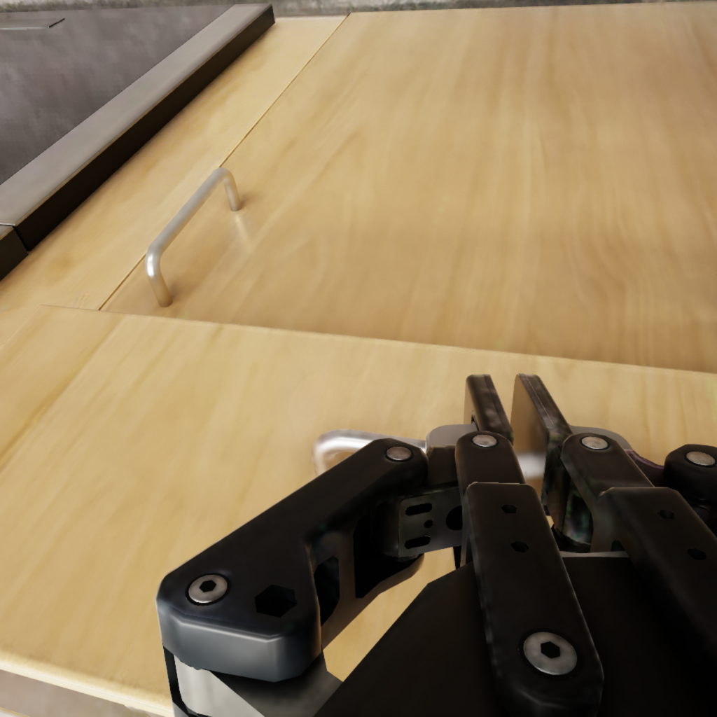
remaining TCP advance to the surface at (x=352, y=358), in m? The approach depth from the fingertips to the surface at (x=352, y=358) is about 0.074 m.
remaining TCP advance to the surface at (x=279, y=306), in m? The approach depth from the fingertips to the surface at (x=279, y=306) is about 0.156 m.
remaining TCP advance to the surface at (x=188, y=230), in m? The approach depth from the fingertips to the surface at (x=188, y=230) is about 0.232 m.
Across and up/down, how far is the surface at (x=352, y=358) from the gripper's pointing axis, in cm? The alignment correction needed for the surface at (x=352, y=358) in gripper coordinates is 4.6 cm to the left and 1.4 cm down.
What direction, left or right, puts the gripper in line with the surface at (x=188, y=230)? Aligning the TCP with the surface at (x=188, y=230) requires a shift to the left.
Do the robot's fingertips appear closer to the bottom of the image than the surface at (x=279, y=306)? Yes.
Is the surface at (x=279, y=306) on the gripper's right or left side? With the gripper as reference, the surface at (x=279, y=306) sits to the left.
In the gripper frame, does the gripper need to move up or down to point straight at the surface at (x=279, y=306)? To aim directly at the surface at (x=279, y=306), the end effector must shift, in its own frame, down.
